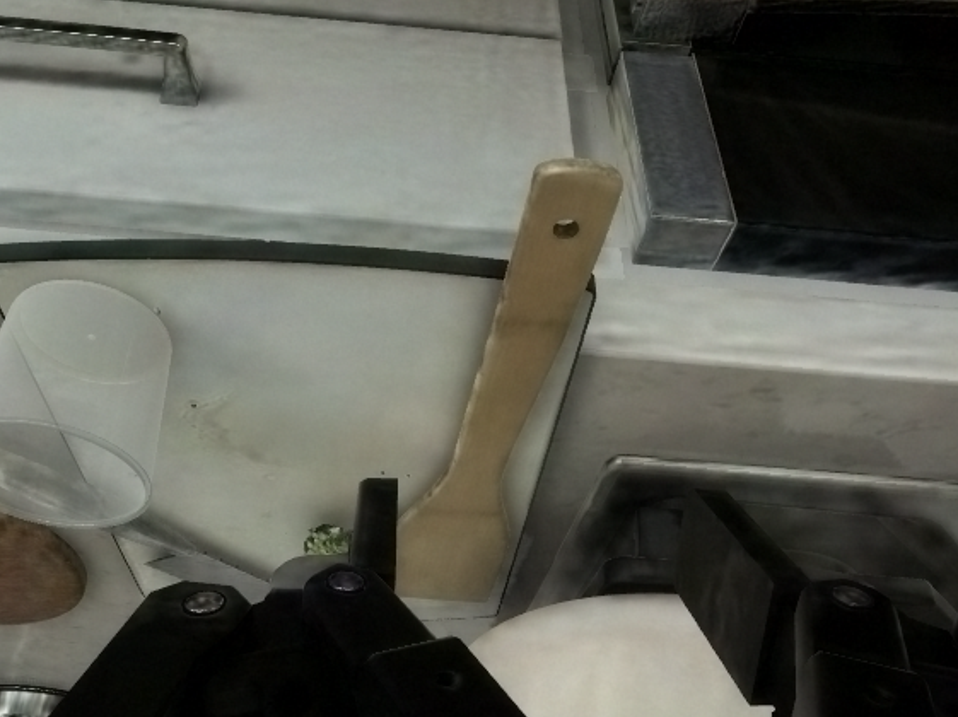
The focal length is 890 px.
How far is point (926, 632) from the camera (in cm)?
12.6
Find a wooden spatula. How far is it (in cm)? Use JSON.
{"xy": [460, 538], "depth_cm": 44.1}
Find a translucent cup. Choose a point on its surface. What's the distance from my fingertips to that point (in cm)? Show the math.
Where the fingertips would meet: at (536, 518), depth ≈ 17.3 cm
Translucent cup: at (75, 396), depth ≈ 28.0 cm
Ahead = object depth - fingertip depth = 28.0 - 17.3 = 10.7 cm
Right of the fingertips ≈ -12.6 cm
Down from the fingertips ≈ -2.6 cm
Distance = √(ahead² + right² + down²) = √(10.7² + (-12.6)² + (-2.6)²) = 16.7 cm
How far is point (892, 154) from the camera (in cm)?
43.6
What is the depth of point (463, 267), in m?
0.30
